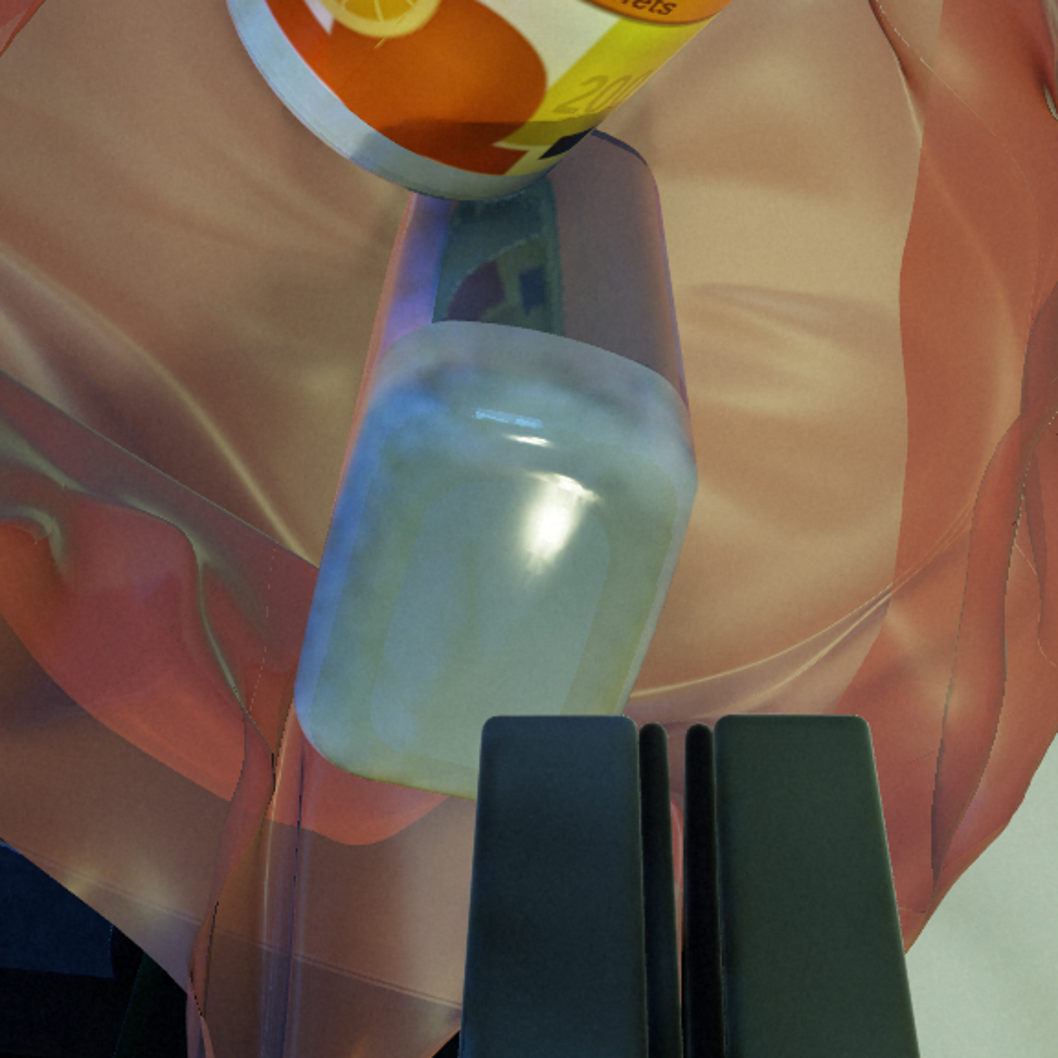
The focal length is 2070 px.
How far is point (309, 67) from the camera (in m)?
0.256
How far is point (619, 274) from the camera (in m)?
0.269
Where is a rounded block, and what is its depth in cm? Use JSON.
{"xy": [526, 447], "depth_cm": 23.5}
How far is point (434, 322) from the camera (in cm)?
24.7
